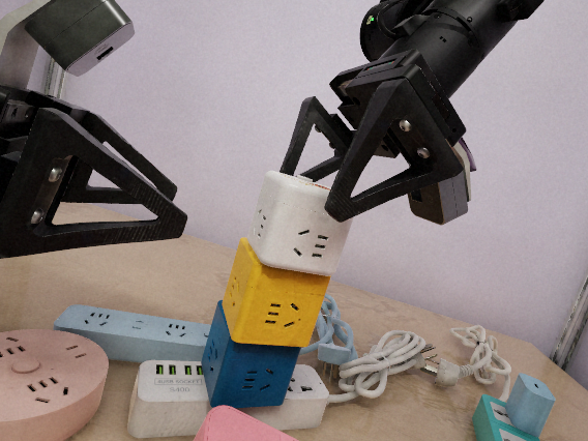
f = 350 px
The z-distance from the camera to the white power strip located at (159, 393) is twenty-six centimetres.
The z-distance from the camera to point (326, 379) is thirty-nine centimetres.
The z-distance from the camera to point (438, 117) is eighteen centimetres.
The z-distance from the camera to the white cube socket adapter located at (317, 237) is twenty-three centimetres.
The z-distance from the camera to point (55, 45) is seventeen centimetres.
